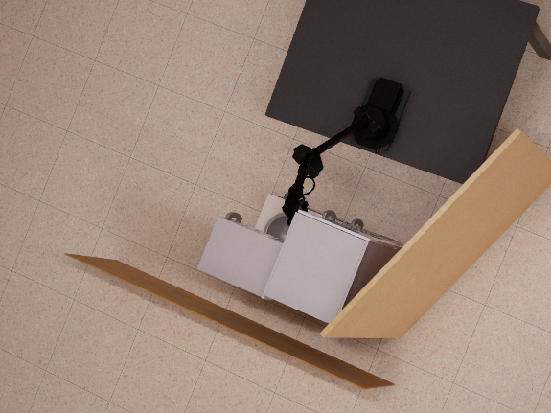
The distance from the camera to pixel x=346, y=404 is five hundred fourteen centimetres.
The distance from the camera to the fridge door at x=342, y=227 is four hundred thirty-two centimetres.
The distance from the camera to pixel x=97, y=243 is five hundred fifty-two centimetres.
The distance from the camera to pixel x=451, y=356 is five hundred three centimetres.
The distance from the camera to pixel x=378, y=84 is four hundred fifty-four centimetres.
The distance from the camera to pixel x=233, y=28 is five hundred forty-two centimetres.
